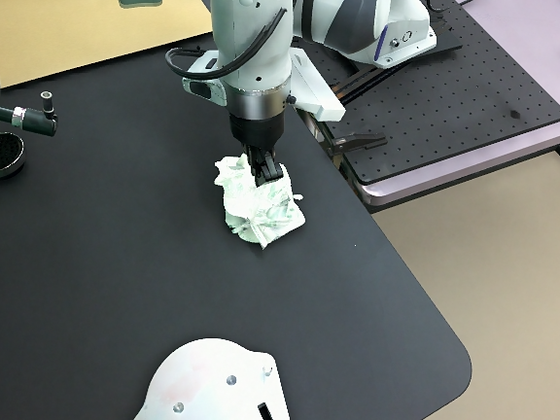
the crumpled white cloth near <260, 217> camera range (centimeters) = 71.7
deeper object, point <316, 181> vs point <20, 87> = point <20, 87>
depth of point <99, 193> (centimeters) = 77.8
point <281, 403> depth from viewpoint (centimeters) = 57.3
